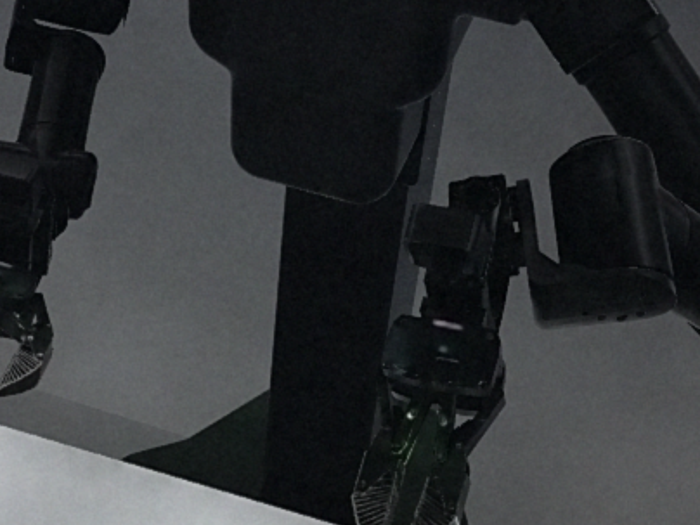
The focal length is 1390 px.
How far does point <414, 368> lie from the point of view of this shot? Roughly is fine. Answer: around 1.0 metres
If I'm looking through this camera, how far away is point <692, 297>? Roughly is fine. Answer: around 1.1 metres
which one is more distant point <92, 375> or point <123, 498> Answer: point <92, 375>
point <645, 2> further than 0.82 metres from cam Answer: yes
